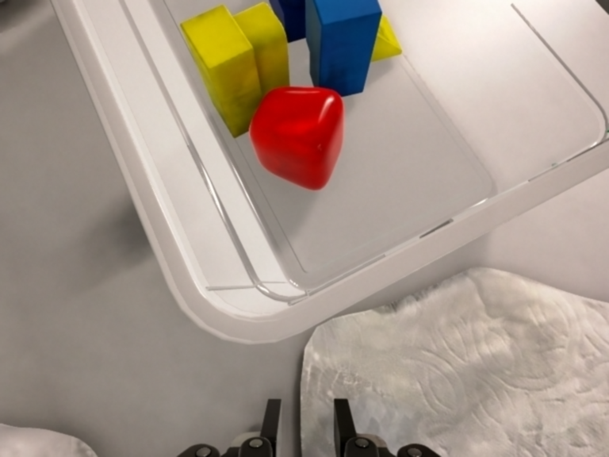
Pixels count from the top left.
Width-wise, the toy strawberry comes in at 5.2 cm.
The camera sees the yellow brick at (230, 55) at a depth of 15.7 cm.
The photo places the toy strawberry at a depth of 16.0 cm.
